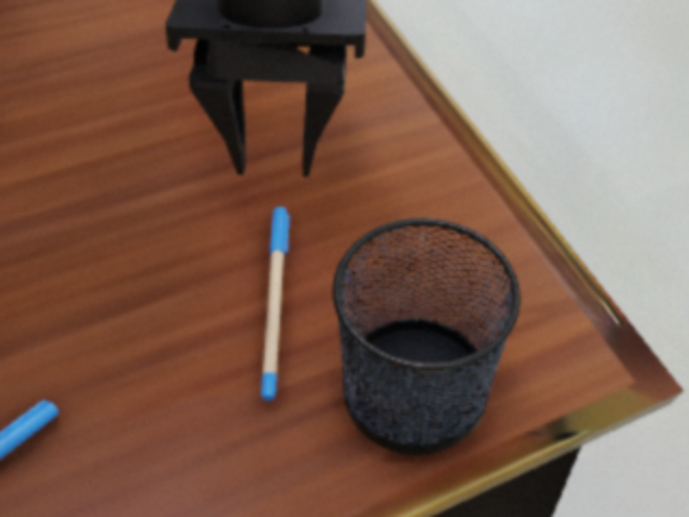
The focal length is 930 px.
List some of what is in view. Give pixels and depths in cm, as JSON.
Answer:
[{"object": "black mesh pen holder", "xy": [408, 352], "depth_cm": 54.5}, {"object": "blue capped pen", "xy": [272, 332], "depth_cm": 54.7}]

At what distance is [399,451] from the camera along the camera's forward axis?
505 millimetres

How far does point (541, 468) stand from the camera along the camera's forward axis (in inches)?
24.16

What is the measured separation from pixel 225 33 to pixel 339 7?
6.9cm

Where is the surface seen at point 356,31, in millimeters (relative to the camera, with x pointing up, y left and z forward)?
(118, -7, 477)

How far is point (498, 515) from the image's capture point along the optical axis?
645 mm

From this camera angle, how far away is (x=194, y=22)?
1.570 feet

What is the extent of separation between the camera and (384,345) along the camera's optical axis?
0.55 meters

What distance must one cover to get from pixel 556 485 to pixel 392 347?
0.20 metres

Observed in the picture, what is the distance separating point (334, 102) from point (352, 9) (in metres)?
0.05

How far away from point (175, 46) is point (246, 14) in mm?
40

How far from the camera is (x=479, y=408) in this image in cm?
49.7

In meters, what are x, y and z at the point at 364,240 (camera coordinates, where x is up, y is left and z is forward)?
(0.010, -0.011, 0.476)

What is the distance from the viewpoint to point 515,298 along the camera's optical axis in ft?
1.48

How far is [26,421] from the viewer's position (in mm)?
511
